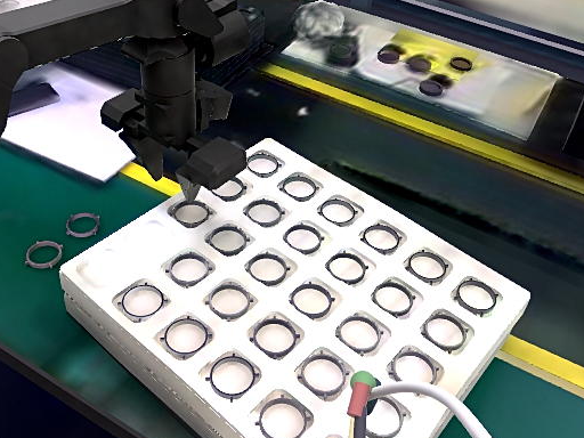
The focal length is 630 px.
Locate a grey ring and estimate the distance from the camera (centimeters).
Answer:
(394, 434), 60.9 centimeters

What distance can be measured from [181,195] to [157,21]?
293mm

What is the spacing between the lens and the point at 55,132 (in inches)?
42.10

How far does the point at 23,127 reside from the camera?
42.26 inches

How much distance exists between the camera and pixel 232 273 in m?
0.737

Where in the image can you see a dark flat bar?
(35,99)

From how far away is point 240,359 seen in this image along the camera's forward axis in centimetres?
65.5

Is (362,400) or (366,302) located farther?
(366,302)

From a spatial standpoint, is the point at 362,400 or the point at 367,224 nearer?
the point at 362,400

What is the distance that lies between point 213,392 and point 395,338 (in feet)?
0.671

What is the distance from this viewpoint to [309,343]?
0.676 m

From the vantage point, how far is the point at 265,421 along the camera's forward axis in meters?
0.615

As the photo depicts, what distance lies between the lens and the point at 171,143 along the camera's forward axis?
2.272ft

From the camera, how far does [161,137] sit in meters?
0.689

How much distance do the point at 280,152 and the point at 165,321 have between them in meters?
0.331

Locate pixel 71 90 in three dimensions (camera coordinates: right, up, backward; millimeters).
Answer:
(-414, 241, -1164)

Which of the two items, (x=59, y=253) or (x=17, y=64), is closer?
(x=17, y=64)

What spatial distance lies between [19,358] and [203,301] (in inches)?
9.70

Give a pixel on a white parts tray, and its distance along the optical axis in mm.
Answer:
(89, 284), 708 mm

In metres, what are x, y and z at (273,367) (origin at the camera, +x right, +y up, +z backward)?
(-0.019, -0.153, -0.651)
